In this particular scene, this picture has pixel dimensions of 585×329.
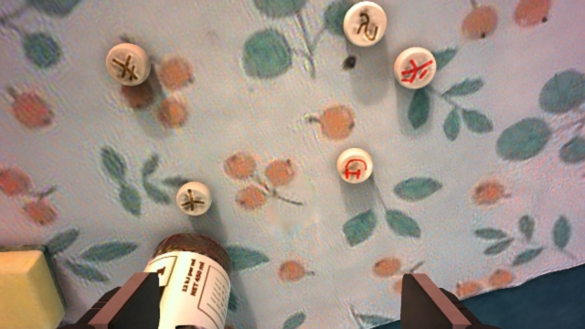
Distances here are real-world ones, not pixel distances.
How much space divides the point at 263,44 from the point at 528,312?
328 mm

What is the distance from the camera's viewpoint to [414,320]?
12.8cm

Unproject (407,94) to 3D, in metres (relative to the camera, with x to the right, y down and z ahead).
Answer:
(0.073, -0.045, 0.254)

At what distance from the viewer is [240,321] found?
354mm

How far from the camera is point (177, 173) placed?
0.917 ft

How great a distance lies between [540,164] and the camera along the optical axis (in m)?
0.280

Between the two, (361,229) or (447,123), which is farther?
(361,229)

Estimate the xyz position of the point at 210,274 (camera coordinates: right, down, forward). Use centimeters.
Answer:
(-5.6, 7.6, 27.3)

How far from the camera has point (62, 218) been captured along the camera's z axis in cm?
29.6

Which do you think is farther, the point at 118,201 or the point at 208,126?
the point at 118,201

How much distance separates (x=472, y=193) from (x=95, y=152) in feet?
0.878

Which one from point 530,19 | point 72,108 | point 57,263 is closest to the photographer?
point 530,19

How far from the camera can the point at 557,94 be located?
25.4 cm

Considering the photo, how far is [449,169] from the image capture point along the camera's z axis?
281mm

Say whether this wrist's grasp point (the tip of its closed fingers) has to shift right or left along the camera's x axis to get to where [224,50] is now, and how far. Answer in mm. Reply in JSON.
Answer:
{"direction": "left", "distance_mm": 37}

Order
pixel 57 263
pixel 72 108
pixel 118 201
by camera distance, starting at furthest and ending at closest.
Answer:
pixel 57 263
pixel 118 201
pixel 72 108

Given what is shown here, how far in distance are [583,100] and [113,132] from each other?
1.006 ft

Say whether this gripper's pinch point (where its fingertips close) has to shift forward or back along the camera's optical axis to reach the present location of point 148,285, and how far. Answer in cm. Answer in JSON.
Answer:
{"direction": "back", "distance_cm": 1.9}

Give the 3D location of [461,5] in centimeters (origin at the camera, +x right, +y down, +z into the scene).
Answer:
(9.6, -9.1, 22.7)

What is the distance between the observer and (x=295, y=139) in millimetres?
268

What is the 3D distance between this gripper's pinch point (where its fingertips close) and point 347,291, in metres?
0.209

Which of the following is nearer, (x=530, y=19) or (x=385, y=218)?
(x=530, y=19)

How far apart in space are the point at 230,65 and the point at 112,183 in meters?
0.123

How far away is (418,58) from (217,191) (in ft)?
0.528

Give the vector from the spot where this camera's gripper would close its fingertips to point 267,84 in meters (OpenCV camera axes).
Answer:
(-0.012, -0.097, 0.103)

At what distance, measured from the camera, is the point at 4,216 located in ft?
0.966

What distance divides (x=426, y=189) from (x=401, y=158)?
33 mm
